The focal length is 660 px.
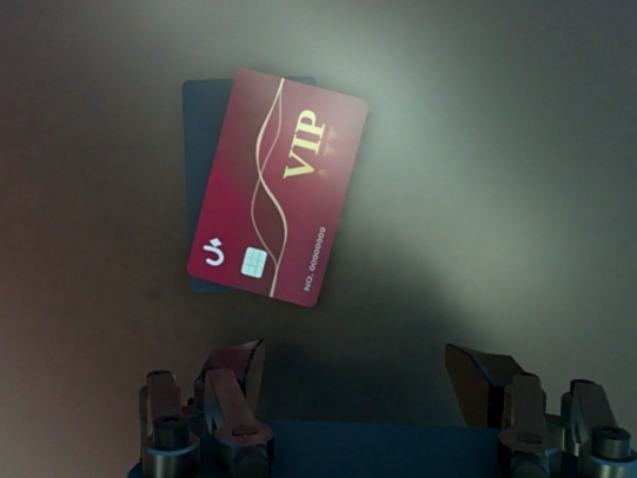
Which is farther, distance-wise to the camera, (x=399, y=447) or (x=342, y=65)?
(x=342, y=65)

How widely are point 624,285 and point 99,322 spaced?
0.215 metres

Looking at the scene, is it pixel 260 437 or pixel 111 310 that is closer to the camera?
pixel 260 437

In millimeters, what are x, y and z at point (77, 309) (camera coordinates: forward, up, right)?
(275, -29, -100)

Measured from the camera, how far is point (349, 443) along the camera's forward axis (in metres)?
0.134

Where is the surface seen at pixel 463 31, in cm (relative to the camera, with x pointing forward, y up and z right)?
(25.9, 8.2, 5.7)

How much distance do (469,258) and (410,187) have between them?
0.037 meters

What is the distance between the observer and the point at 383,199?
0.268 meters

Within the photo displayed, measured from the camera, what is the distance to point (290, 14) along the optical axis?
0.848 ft

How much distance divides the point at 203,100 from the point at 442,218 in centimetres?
10.7

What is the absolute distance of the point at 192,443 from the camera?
11.9 cm

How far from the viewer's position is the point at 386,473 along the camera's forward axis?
123 mm

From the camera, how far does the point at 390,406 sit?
0.917ft

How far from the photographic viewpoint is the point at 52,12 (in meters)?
0.259

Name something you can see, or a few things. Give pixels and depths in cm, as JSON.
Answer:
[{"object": "dark card", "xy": [204, 139], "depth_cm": 26.3}, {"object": "red vip card", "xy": [292, 148], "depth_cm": 26.1}]

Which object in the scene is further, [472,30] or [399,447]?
[472,30]

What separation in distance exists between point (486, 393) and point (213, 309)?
13.2 cm

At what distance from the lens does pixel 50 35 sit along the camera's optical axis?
260mm
